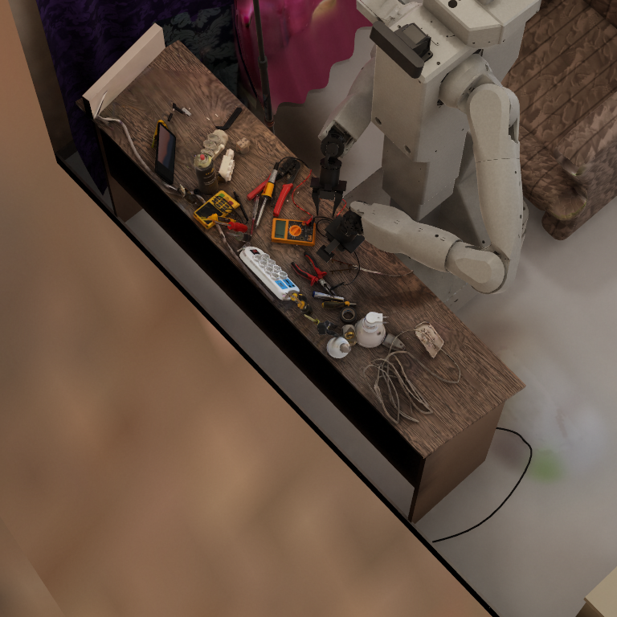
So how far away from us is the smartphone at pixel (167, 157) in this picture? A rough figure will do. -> about 4.6 meters
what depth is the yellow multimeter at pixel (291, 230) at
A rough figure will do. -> about 4.5 meters
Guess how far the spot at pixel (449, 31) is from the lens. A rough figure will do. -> about 4.0 meters
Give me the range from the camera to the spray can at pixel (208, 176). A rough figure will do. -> about 4.5 meters
